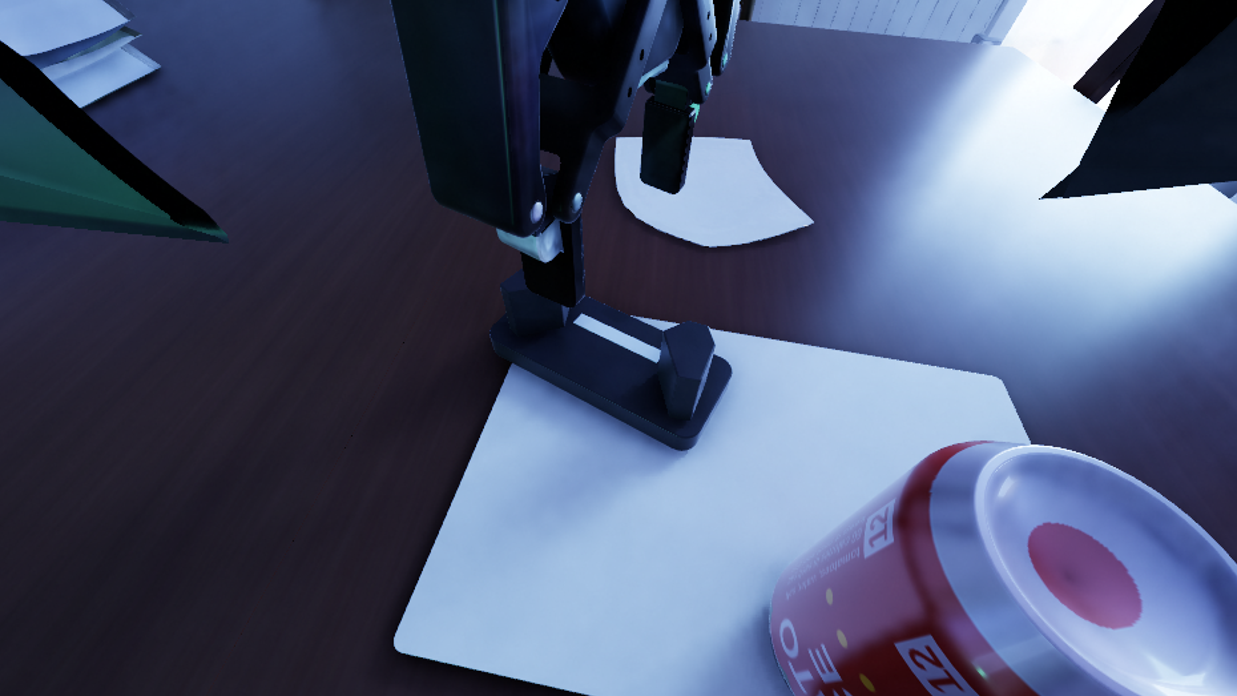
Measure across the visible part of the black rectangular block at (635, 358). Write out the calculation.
Physical size ≈ 13.2 cm
Edges: (500, 285), (719, 403)
Size in the image = sqrt((719 - 500)^2 + (403 - 285)^2) = 249 px
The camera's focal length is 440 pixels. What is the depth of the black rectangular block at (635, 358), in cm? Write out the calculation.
Distance = focal length * physical size / size in the image = 440 * 13.2 / 249 = 23.3 cm
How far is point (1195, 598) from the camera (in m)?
0.086
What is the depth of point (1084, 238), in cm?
39.5
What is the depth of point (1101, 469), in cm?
9.8
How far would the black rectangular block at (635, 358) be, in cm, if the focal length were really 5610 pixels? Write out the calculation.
Distance = focal length * physical size / size in the image = 5610 * 13.2 / 249 = 297.4 cm
